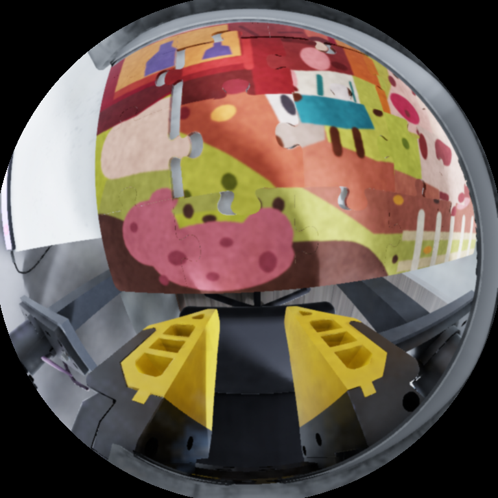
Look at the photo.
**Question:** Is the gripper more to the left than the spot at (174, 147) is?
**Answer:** no

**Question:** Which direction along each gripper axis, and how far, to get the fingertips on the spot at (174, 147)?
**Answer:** 34 millimetres to the left; 85 millimetres up; 9 millimetres forward

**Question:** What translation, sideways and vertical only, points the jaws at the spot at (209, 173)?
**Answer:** 18 millimetres to the left; 71 millimetres up

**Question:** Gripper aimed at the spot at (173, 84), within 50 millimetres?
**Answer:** no

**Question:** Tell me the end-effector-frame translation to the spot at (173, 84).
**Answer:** 39 millimetres to the left; 122 millimetres up; 15 millimetres forward

